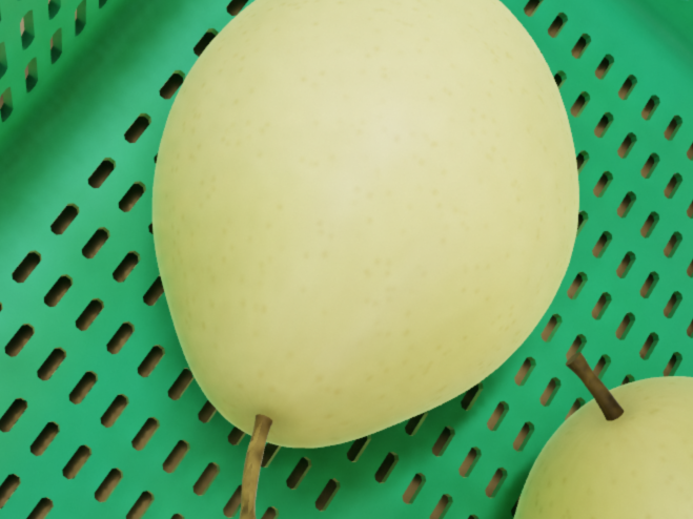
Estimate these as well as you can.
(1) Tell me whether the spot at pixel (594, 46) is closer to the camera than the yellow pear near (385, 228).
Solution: Nope
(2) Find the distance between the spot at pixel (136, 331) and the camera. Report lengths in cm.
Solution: 23.5 cm
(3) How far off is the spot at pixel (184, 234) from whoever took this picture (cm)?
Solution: 19.0 cm
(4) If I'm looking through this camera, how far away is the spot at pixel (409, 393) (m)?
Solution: 0.191 m
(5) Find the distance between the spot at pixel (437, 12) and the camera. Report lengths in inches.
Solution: 7.7 in
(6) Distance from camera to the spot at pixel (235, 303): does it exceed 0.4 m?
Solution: Nope
